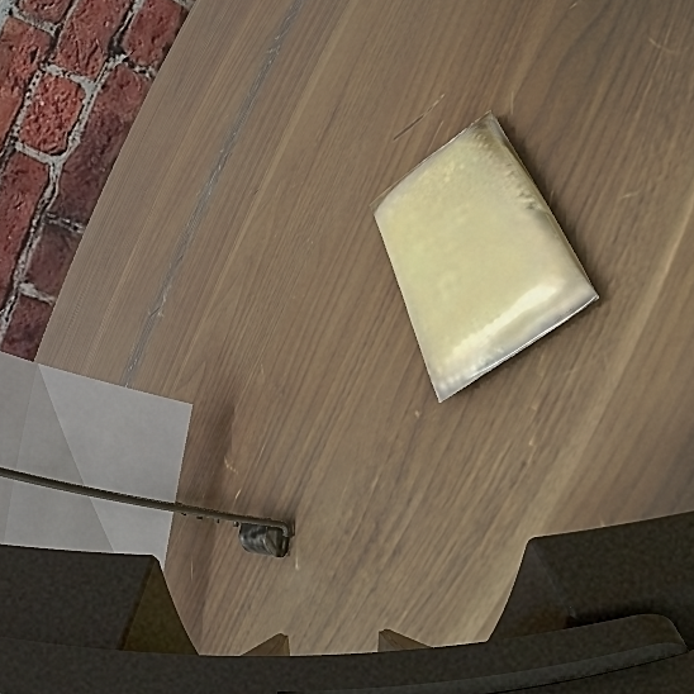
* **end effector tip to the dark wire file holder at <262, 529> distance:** 6.6 inches
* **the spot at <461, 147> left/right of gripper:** right
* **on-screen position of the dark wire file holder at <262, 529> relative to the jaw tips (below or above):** above
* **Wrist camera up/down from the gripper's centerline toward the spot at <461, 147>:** up
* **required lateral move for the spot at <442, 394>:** right
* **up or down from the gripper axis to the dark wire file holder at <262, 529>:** down
